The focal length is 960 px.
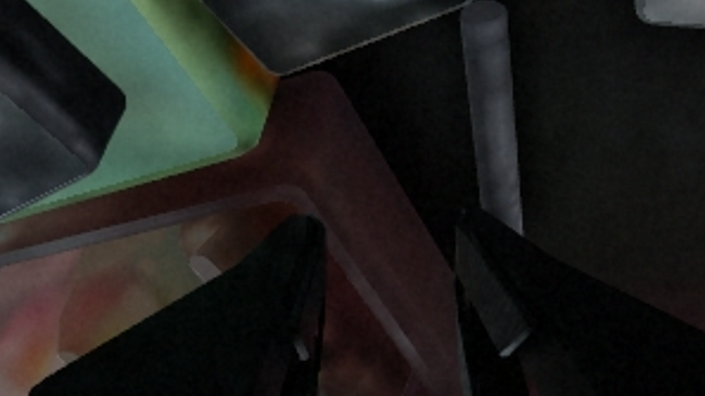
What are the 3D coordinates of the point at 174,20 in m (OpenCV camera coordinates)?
(-0.032, -0.032, 0.175)

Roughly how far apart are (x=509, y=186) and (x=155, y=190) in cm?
8.3

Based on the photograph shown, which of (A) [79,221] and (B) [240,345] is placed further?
(A) [79,221]

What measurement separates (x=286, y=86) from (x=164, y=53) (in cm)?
5.0

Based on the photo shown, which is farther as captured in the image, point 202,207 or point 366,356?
point 366,356

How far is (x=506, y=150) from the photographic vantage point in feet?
0.728

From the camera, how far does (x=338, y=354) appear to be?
0.736 feet

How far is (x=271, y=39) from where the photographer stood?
7.29 inches

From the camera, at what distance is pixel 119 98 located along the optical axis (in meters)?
0.184

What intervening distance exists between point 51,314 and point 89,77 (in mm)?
67

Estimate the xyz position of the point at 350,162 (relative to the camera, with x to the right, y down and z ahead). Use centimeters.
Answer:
(-0.1, -0.8, 22.1)

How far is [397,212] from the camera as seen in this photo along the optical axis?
240 mm

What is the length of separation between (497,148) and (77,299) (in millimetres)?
100

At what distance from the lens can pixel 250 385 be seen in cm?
8.8

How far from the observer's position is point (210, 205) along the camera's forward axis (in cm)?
20.5

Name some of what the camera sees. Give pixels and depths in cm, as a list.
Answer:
- thin grey rod (492, 112): 21.3 cm

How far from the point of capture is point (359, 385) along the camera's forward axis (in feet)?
0.759

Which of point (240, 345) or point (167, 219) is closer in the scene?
point (240, 345)
